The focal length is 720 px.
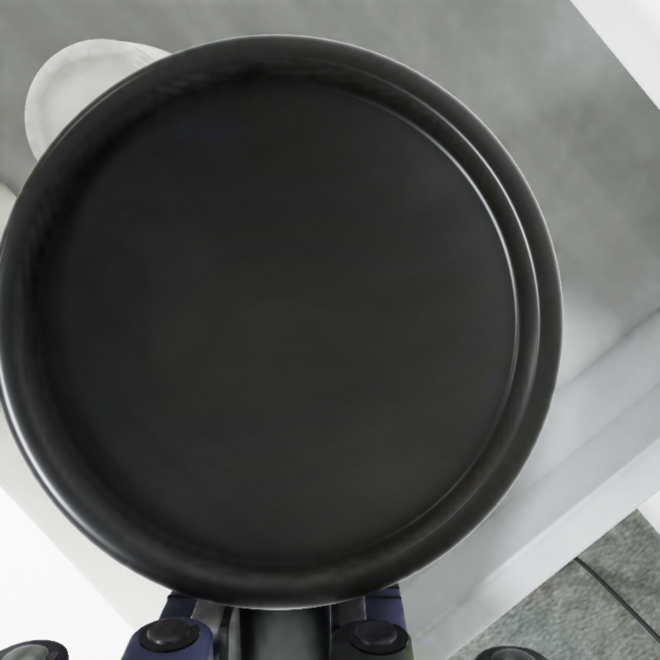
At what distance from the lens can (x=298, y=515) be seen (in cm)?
11.3

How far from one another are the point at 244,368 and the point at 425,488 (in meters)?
0.034

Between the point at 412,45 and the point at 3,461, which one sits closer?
the point at 3,461

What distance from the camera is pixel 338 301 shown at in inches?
4.45

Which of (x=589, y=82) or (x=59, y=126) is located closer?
(x=59, y=126)

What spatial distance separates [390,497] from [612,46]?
0.094 meters

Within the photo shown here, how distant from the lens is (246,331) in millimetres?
113

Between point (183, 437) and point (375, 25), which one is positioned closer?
point (183, 437)

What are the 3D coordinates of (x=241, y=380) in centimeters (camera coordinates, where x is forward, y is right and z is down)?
(11.3, -1.4, 0.8)

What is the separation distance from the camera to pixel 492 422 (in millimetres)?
113

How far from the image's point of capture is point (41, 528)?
192 mm

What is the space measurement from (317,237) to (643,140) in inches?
9.54

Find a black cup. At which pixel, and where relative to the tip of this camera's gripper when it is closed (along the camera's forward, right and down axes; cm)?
(229, 346), offset (-3.7, -0.8, -5.0)

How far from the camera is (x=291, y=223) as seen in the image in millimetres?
113

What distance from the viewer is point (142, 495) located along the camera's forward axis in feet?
0.371

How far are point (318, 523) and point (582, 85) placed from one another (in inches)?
10.05

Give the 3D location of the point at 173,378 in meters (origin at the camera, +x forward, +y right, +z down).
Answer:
(0.113, -0.024, 0.008)

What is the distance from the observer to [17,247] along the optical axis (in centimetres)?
10.8
